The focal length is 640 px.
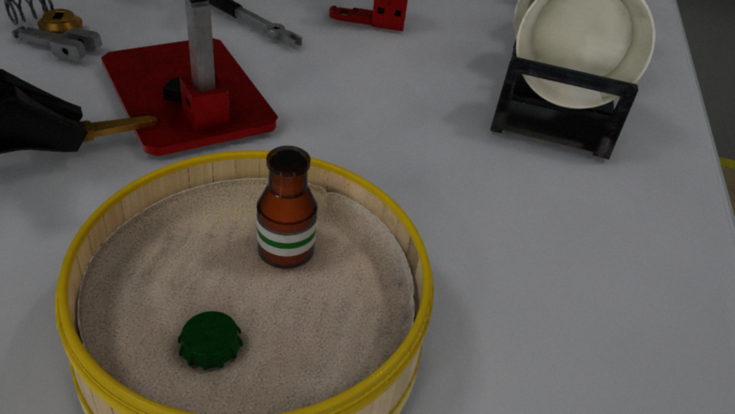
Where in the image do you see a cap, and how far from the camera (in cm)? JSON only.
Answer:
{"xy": [205, 347], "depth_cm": 35.0}

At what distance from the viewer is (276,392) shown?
0.347 metres

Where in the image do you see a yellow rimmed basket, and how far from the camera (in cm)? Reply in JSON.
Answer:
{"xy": [154, 187], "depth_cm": 42.4}

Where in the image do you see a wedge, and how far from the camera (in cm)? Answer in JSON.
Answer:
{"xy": [103, 131], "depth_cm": 52.7}

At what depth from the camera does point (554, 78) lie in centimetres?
56.6

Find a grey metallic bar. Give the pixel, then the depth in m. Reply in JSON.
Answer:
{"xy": [195, 34], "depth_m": 0.504}

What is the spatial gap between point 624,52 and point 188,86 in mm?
393

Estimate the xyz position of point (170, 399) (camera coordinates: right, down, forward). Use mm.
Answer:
(-103, 101, 338)

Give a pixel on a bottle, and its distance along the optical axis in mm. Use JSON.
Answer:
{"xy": [296, 238], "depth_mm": 396}

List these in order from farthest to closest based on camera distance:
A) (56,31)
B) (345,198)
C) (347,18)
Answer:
(347,18) → (56,31) → (345,198)

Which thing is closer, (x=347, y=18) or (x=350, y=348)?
(x=350, y=348)

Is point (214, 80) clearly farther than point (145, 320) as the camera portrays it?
Yes

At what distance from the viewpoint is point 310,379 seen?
1.165 feet

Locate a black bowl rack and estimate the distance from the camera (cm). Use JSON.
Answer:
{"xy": [519, 104], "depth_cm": 59.1}

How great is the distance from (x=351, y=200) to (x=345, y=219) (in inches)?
0.60

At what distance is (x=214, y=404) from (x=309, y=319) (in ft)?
0.248

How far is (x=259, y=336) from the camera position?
0.374m

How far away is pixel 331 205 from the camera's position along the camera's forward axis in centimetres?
45.7

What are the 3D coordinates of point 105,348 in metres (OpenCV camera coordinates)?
(-0.145, 0.078, 0.357)

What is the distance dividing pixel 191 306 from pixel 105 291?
0.172 feet

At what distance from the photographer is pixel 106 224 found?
1.306 ft

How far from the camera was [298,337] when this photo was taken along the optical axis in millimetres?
376

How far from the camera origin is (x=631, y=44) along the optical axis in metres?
0.587
